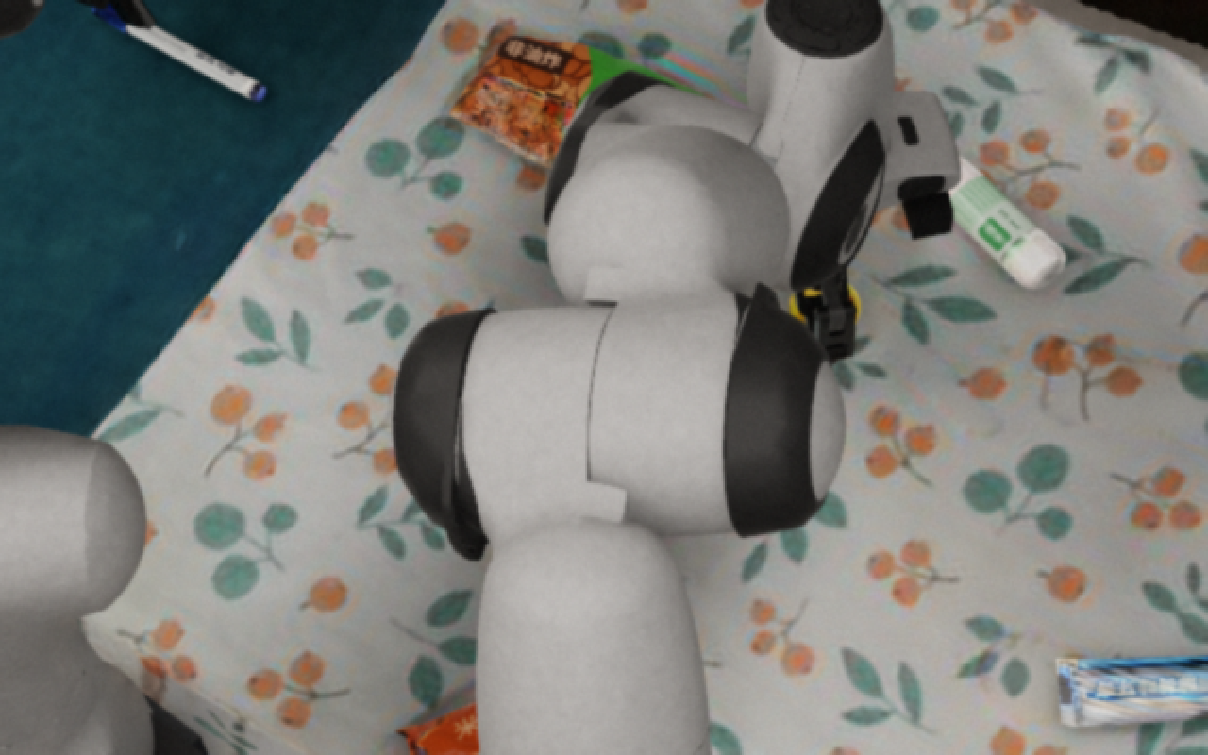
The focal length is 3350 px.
Measured along its longest side, the white bottle at (989, 219) is about 0.1 metres.
The actual distance between the white bottle at (989, 219) and the white marker pen at (168, 42) is close to 0.6 metres.
